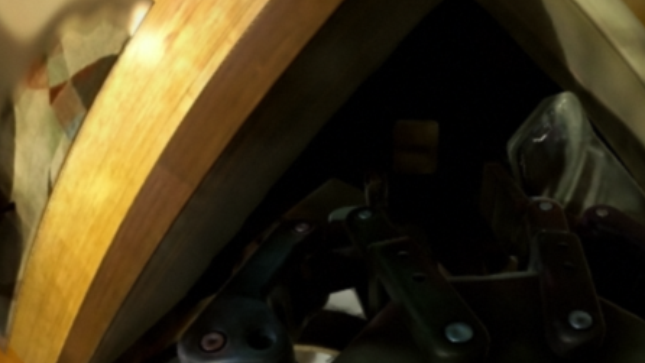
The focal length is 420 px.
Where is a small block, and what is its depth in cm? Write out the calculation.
Pixel: (418, 143)
Edge pixels: (415, 120), (415, 173)
Size in the image = 173 - 120 = 53 px
Actual size ≈ 2.6 cm
Distance = focal length · actual size / size in the image = 420 · 2.6 / 53 = 20.6 cm
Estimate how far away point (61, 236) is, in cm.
138.1
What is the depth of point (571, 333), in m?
0.069
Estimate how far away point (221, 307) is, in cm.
8.8
